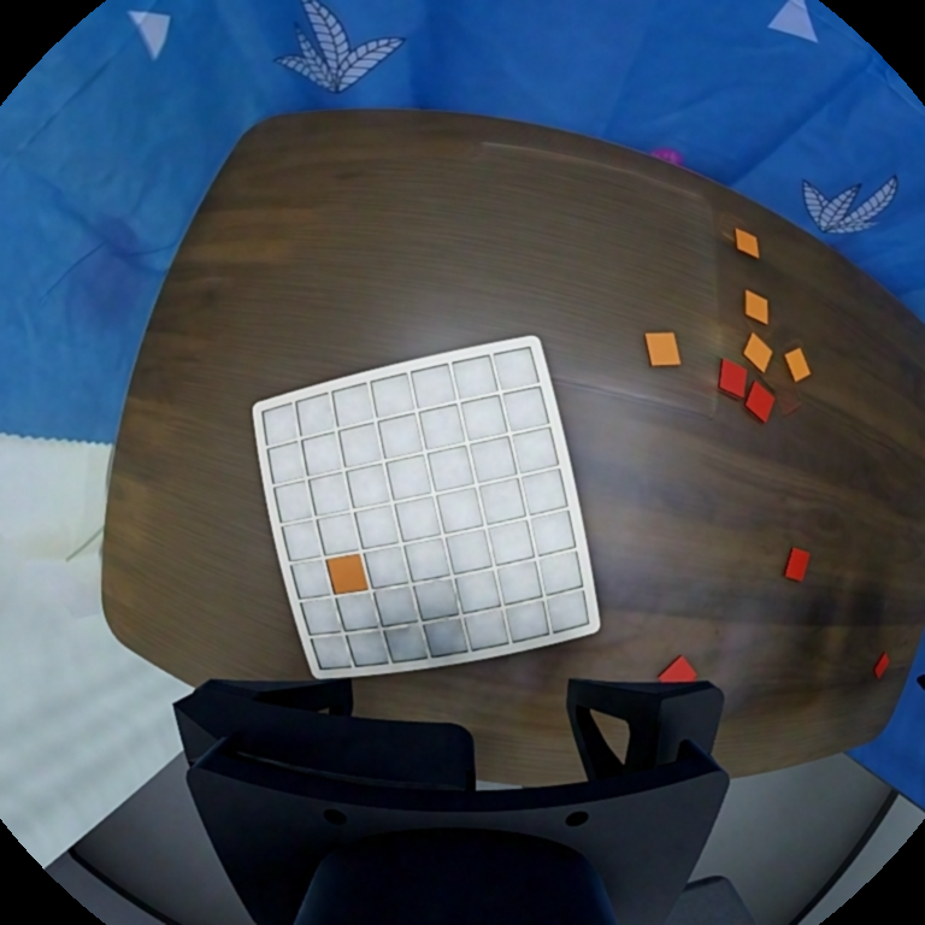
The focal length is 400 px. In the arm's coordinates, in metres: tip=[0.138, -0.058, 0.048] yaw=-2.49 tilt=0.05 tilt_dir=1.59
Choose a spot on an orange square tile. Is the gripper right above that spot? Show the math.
Orange square tile: at (347, 573)
Going straight down, the gripper lands at: (466, 607)
Offset right in the image ≈ -0.084 m
Offset up in the image ≈ 0.022 m
Image right, in the arm's axes = (cos(yaw), sin(yaw)) = (cos(-2.49), sin(-2.49)) = (-0.795, -0.606)
Image up, in the arm's axes = (-sin(yaw), cos(yaw)) = (0.606, -0.795)
Move = offset right · image right + offset up · image up = -0.084 · (-0.795, -0.606) + 0.022 · (0.606, -0.795) = (0.080, 0.033) m
Goal = tip + move = (0.138, -0.058) + (0.080, 0.033) = (0.218, -0.025) m
Distance to move = √(0.080² + 0.033²) = 0.087 m
Lined up (within 0.02 m)? 0.087 ≥ 0.02, so no
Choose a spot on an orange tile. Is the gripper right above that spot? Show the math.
Orange tile: at (667, 355)
Going straight down, the gripper lands at: (466, 607)
Offset right in the image ≈ 0.153 m
Offset up in the image ≈ 0.183 m
Image right, in the arm's axes = (cos(yaw), sin(yaw)) = (cos(-2.49), sin(-2.49)) = (-0.795, -0.606)
Image up, in the arm's axes = (-sin(yaw), cos(yaw)) = (0.606, -0.795)
Move = offset right · image right + offset up · image up = 0.153 · (-0.795, -0.606) + 0.183 · (0.606, -0.795) = (-0.011, -0.238) m
Goal = tip + move = (0.138, -0.058) + (-0.011, -0.238) = (0.127, -0.296) m
Distance to move = √((-0.011)² + (-0.238)²) = 0.238 m
Lined up (within 0.02 m)? 0.238 ≥ 0.02, so no
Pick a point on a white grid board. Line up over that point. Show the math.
White grid board: at (384, 443)
Going straight down, the gripper lands at: (466, 607)
Offset right in the image ≈ -0.057 m
Offset up in the image ≈ 0.114 m
Image right, in the arm's axes = (cos(yaw), sin(yaw)) = (cos(-2.49), sin(-2.49)) = (-0.795, -0.606)
Image up, in the arm's axes = (-sin(yaw), cos(yaw)) = (0.606, -0.795)
Move = offset right · image right + offset up · image up = -0.057 · (-0.795, -0.606) + 0.114 · (0.606, -0.795) = (0.114, -0.056) m
Goal = tip + move = (0.138, -0.058) + (0.114, -0.056) = (0.252, -0.114) m
Distance to move = √(0.114² + (-0.056)²) = 0.127 m
Lined up already (within 0.02 m)? 0.127 ≥ 0.02, so no
